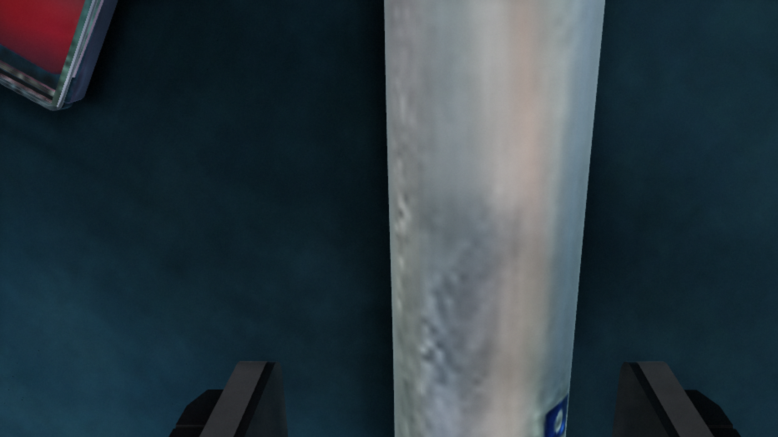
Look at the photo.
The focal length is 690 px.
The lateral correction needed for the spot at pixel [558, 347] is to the right.
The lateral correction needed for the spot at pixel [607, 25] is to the right.
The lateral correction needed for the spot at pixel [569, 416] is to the right.
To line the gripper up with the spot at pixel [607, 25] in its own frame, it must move 6.4cm up.
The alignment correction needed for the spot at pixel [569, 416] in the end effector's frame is 3.1cm right and 2.7cm down.
